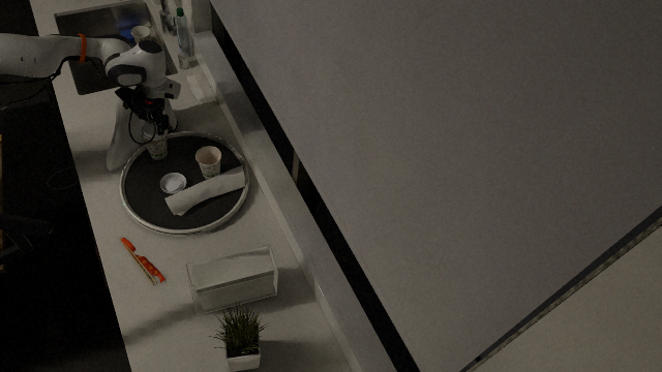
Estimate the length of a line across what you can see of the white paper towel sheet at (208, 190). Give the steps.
Actual size ≈ 28.8 cm
Endpoints: (169, 208), (244, 175)
Size in pixels = √((244 - 169)² + (208 - 175)²) = 82 px
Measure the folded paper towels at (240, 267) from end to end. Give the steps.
Actual size ≈ 23.4 cm
Endpoints: (193, 279), (271, 260)
Size in pixels = √((271 - 193)² + (279 - 260)²) = 80 px
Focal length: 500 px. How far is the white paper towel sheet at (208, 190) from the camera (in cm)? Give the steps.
Distance from the camera = focal length × actual size / size in pixels = 500 × 28.8 / 82 = 175.6 cm
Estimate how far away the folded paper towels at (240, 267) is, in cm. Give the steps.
Distance from the camera = focal length × actual size / size in pixels = 500 × 23.4 / 80 = 146.2 cm
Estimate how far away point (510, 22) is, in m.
0.638
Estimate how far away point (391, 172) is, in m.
1.057
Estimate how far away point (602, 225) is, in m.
0.607
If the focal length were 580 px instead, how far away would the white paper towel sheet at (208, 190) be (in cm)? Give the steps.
Distance from the camera = focal length × actual size / size in pixels = 580 × 28.8 / 82 = 203.7 cm
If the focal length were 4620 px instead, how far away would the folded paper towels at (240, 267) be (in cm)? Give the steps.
Distance from the camera = focal length × actual size / size in pixels = 4620 × 23.4 / 80 = 1351.3 cm
